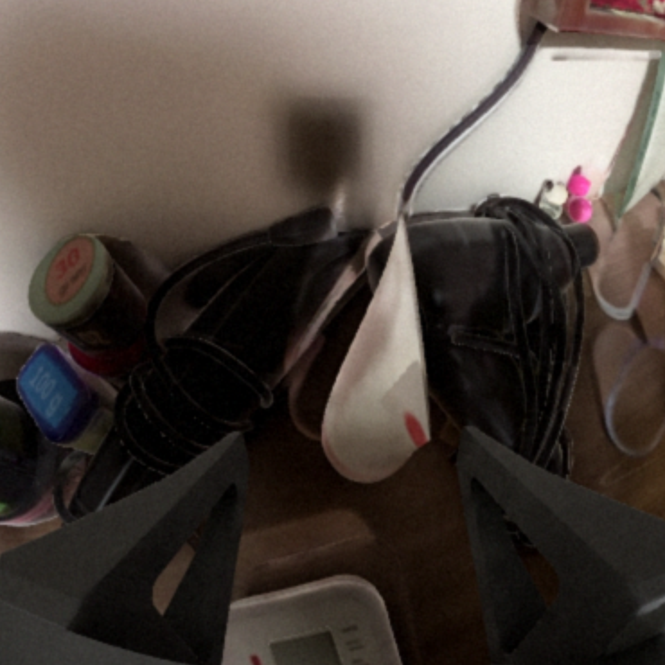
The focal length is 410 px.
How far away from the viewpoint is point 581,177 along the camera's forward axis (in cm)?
29.3

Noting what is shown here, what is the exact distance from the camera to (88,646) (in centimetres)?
3.1

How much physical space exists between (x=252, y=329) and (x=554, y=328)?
19.5 centimetres

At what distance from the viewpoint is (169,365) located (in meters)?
0.226

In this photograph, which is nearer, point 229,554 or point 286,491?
point 229,554

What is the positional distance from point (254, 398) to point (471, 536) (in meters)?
0.171

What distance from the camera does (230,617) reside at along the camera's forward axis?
0.174 m

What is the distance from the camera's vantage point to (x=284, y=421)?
0.265 m

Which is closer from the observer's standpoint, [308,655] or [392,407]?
[392,407]

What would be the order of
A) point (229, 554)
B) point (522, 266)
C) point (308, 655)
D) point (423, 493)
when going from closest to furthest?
1. point (229, 554)
2. point (308, 655)
3. point (522, 266)
4. point (423, 493)

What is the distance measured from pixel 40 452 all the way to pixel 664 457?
441 mm

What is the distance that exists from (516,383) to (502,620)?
16.1 centimetres

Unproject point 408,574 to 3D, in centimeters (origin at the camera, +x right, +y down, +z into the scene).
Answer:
(4.6, 14.9, 21.9)

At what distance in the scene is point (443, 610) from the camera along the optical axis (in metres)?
0.207

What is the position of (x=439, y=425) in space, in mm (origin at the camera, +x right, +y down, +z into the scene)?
(70, 61, 258)

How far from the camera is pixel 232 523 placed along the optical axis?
0.096m

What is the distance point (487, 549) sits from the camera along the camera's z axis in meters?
0.087
